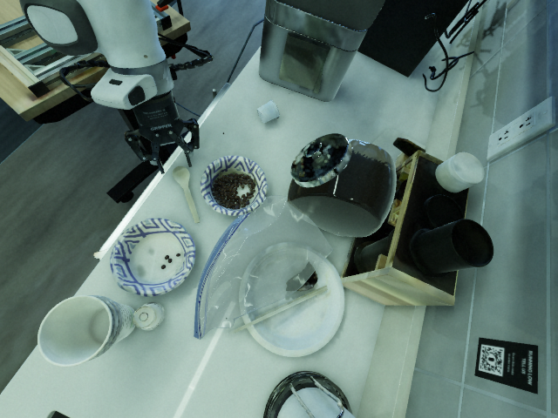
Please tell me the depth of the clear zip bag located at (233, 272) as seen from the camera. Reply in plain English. The z-distance from the camera to the clear zip bag located at (233, 272) is 47.9 cm.
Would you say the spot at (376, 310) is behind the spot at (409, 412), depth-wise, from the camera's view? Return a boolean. True
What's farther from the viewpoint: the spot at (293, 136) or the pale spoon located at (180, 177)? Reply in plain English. For the spot at (293, 136) versus the pale spoon located at (180, 177), the deeper object is the spot at (293, 136).
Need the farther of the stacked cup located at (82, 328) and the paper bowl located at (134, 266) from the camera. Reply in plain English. In terms of distance to the camera, between the stacked cup located at (82, 328) and the paper bowl located at (134, 266) the larger belongs to the paper bowl.
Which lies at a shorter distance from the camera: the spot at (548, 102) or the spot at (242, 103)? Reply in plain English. Measured from the camera, the closer of the spot at (548, 102) and the spot at (242, 103) is the spot at (548, 102).
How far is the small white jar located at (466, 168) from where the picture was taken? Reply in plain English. The image puts the small white jar located at (466, 168) at a depth of 44.5 cm.
